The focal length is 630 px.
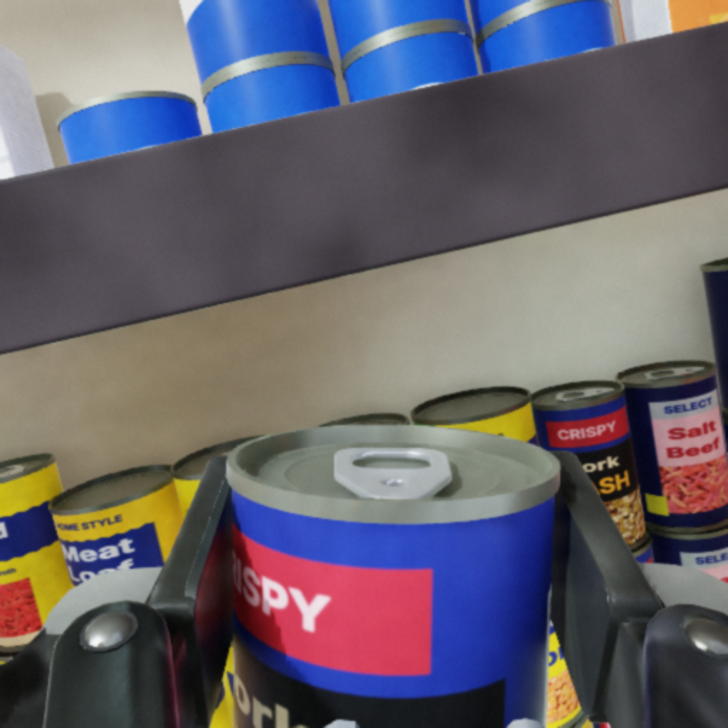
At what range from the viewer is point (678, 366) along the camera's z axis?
1.243ft

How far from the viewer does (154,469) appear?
369mm

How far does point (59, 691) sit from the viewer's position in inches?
2.41

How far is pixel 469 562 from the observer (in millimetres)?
81

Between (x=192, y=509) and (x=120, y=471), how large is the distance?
11.98 inches

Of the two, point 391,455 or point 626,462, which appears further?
point 626,462

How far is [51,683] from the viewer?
6.2 cm

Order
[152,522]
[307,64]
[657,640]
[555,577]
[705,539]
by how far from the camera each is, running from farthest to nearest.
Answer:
[705,539]
[152,522]
[307,64]
[555,577]
[657,640]

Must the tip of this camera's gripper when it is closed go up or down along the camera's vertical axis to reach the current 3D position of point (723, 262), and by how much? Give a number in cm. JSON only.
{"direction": "up", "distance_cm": 8.4}

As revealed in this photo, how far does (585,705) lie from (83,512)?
0.918ft

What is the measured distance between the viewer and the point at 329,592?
0.081 meters

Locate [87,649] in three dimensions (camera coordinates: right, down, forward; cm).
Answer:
(-2.9, 2.9, 6.5)

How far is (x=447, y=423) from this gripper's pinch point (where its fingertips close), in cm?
20.6

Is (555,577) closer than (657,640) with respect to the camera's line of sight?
No

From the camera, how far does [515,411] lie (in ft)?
1.053

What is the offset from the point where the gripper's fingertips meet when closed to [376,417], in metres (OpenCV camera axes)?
(0.002, 0.008, 0.251)

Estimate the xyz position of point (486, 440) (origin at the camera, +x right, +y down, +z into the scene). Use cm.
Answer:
(2.3, 1.4, 12.1)

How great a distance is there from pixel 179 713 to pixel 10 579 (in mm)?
309

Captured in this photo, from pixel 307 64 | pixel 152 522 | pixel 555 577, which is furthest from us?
pixel 152 522

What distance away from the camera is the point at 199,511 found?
0.092 meters

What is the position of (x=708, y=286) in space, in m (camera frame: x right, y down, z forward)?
(0.196, -0.044, 0.359)

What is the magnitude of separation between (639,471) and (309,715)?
1.065 ft

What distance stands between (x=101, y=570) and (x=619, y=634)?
294 mm

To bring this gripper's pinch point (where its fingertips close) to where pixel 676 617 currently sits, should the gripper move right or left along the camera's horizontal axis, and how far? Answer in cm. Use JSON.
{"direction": "right", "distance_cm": 3.0}

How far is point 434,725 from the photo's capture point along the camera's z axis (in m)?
0.081

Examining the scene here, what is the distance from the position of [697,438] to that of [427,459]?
28.7 centimetres

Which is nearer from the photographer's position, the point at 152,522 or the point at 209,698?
the point at 209,698
